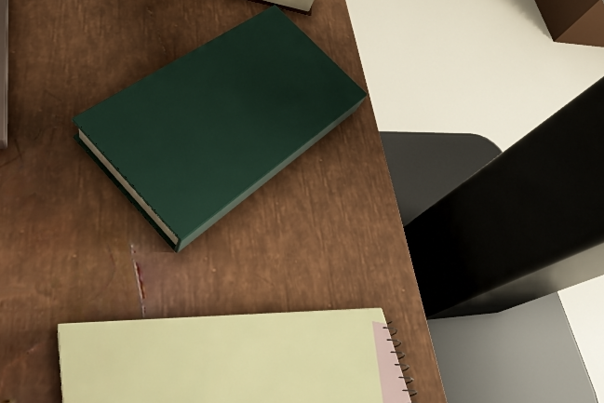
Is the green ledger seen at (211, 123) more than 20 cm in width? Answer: no
